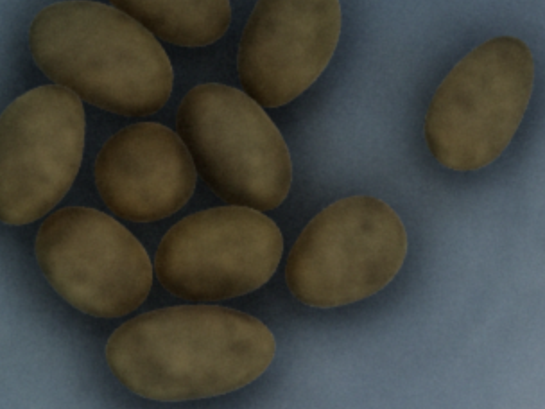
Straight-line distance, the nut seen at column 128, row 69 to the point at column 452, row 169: 5 cm.
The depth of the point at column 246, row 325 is 25 cm.
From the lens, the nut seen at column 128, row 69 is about 26 cm away.
